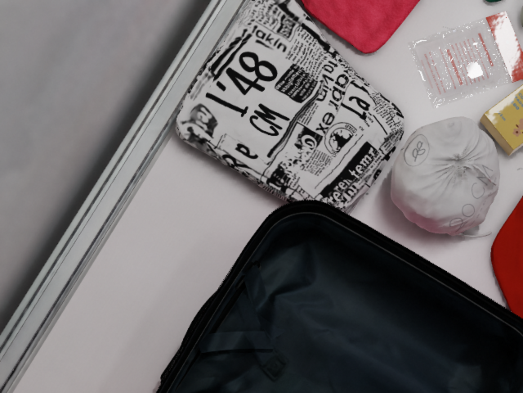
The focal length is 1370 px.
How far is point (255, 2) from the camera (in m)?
1.91
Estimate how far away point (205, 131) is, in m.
1.87
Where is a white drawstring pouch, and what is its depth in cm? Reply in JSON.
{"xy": [450, 158], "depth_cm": 178.8}
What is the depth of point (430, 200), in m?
1.79
